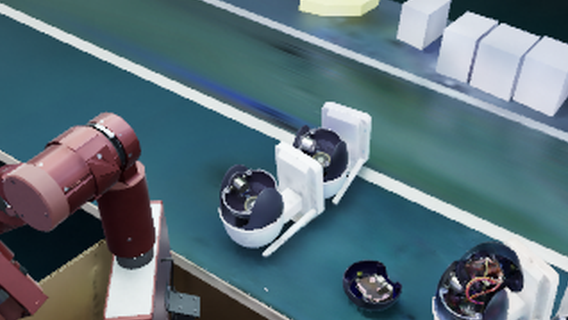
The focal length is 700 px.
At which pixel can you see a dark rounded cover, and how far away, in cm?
(372, 279), 124.1 cm

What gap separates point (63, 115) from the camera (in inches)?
65.40

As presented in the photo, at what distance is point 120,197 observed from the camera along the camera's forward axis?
24.20 inches

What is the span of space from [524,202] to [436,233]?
0.248 m

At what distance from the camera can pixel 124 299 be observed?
648mm

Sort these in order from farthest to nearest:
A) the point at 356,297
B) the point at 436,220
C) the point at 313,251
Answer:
1. the point at 436,220
2. the point at 313,251
3. the point at 356,297

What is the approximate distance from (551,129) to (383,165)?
494mm

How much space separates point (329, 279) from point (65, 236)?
54.86 inches

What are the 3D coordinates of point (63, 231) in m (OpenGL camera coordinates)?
(-0.754, -0.244, -2.421)

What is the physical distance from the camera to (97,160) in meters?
0.562

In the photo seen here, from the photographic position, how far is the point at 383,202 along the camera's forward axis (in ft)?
4.821

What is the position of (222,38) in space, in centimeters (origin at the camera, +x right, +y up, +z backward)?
(-18.2, 35.9, -205.6)

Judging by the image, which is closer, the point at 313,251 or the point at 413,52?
the point at 313,251

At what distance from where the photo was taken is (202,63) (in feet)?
6.308

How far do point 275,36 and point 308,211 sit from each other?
86.1cm

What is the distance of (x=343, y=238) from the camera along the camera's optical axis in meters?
1.371

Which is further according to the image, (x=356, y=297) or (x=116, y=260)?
(x=356, y=297)

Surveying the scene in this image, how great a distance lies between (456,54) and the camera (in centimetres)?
188.9
